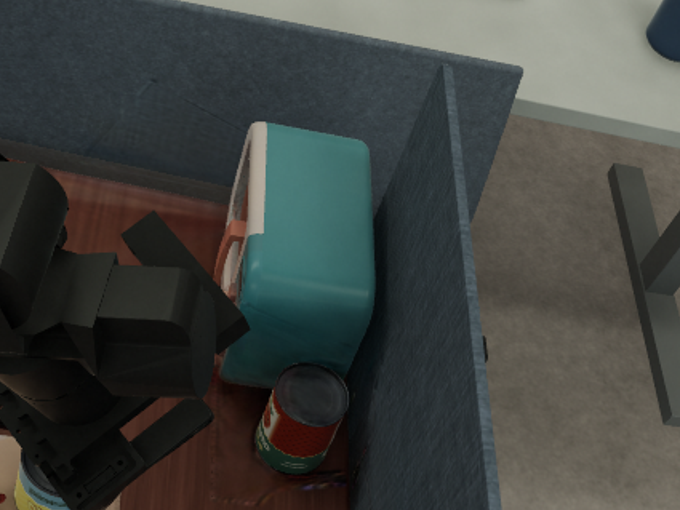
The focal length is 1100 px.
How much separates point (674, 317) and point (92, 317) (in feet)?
5.808

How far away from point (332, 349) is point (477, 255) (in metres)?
1.243

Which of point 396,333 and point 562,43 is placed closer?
point 396,333

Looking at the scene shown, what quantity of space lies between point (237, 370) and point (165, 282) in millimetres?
404

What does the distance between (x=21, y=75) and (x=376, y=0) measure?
1.479 ft

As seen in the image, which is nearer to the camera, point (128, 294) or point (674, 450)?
point (128, 294)

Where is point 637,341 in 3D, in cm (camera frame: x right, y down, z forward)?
(58.1, 16.8, 211.5)

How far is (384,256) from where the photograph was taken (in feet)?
3.246

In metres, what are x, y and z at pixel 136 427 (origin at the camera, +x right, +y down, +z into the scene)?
(-0.174, 0.149, 0.950)

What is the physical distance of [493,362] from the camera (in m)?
1.988

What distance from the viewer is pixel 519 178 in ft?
7.634

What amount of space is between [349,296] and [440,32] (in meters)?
0.552

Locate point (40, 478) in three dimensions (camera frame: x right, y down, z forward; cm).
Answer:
(-19.6, 14.7, 72.6)

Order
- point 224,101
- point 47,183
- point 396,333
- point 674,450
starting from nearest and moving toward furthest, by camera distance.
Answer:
point 47,183
point 396,333
point 224,101
point 674,450

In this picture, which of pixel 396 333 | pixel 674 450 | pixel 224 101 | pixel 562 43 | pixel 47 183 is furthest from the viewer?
pixel 674 450

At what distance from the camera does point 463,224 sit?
0.791 metres

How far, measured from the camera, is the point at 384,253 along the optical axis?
3.252 feet

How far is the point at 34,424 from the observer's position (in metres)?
0.666

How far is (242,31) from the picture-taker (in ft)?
3.661

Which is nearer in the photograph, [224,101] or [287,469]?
[287,469]

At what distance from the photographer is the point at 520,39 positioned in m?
1.390

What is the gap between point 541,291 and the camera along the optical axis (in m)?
2.132

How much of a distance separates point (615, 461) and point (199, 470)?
3.820ft
